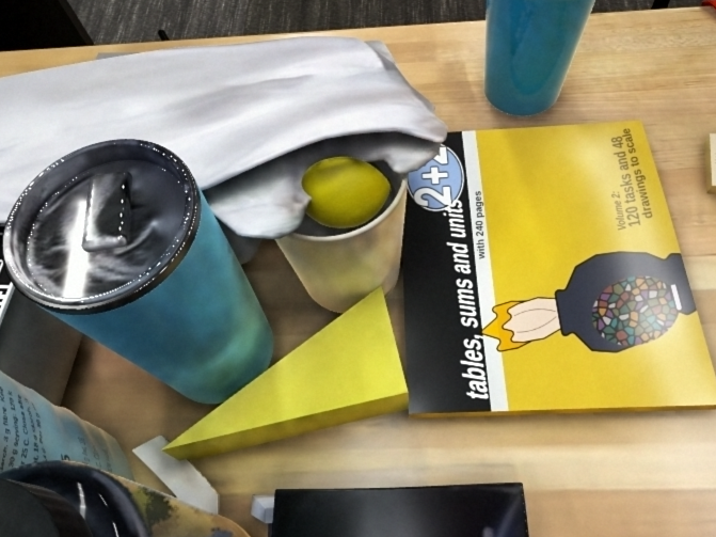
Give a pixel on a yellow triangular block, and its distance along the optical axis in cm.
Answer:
(316,378), 36.1 cm

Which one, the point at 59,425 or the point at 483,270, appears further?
the point at 483,270

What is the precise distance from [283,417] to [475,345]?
134mm

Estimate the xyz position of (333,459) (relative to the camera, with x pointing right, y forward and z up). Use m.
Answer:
(-0.016, 0.372, -0.121)

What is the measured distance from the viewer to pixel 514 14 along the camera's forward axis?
40.7cm

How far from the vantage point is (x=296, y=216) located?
0.993 ft

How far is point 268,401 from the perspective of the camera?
1.169 feet

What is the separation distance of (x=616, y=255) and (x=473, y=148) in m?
0.14

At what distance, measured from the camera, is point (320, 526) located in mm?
302

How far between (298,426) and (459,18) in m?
1.96

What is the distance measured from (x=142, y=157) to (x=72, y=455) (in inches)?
6.43

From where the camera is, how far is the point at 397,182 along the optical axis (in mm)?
362

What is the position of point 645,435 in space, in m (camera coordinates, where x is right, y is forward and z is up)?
(0.178, 0.361, -0.103)

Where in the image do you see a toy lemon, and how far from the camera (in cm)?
(334,187), 31.4 cm

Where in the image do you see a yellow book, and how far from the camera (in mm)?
[522, 320], 393 mm

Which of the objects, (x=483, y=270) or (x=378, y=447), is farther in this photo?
(x=483, y=270)

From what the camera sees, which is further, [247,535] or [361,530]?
[247,535]

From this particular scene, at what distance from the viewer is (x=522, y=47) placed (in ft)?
1.40

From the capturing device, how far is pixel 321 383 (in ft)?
1.18

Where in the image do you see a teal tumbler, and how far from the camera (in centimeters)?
[177,326], 27.6 centimeters

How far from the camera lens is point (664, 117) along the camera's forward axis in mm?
479
